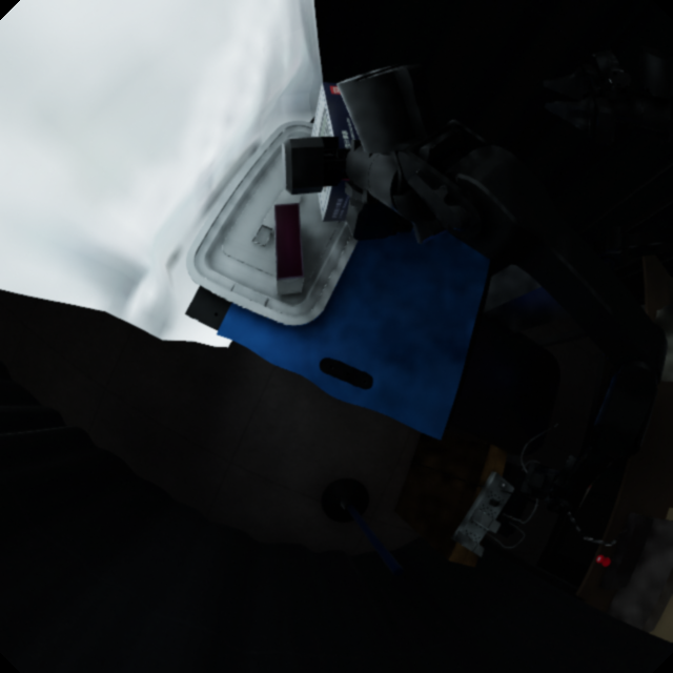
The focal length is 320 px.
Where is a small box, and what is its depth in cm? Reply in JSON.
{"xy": [293, 250], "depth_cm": 41.5}
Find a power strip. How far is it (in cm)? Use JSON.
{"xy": [492, 496], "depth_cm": 72.9}
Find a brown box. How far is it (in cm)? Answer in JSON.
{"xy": [428, 514], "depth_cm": 91.3}
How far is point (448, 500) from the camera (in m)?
0.850
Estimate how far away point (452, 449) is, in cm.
95.8
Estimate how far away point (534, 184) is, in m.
0.177
